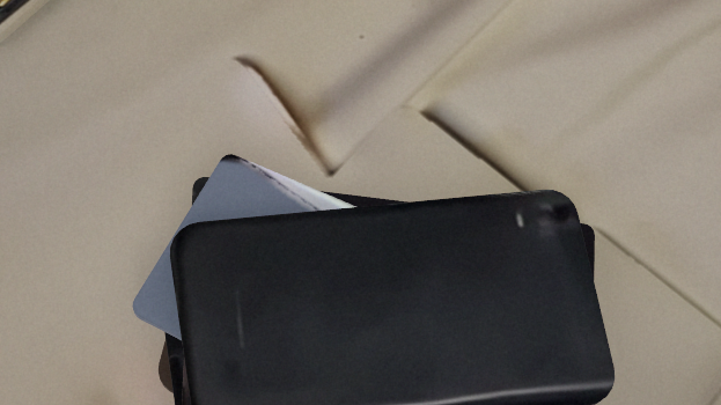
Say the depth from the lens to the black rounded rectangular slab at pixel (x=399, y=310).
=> 43.7cm.
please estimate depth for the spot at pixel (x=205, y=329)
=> 43.1cm.
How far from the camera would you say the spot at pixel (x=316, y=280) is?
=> 43.8cm.
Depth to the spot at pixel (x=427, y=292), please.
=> 44.0cm.
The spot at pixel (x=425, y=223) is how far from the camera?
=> 44.6cm.
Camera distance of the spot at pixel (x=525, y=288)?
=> 44.2cm.
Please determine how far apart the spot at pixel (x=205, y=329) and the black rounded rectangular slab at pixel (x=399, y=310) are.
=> 6.1cm.
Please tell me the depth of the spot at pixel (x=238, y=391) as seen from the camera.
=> 42.6cm.
